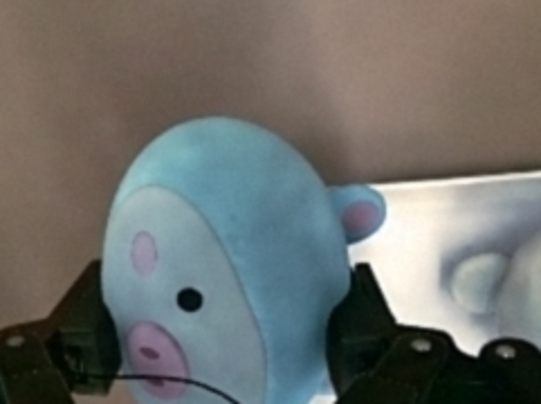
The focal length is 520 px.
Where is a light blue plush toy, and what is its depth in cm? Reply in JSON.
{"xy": [182, 288], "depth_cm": 11.5}
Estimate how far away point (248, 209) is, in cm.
12.0
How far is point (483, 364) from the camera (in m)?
0.097
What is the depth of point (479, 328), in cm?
24.7
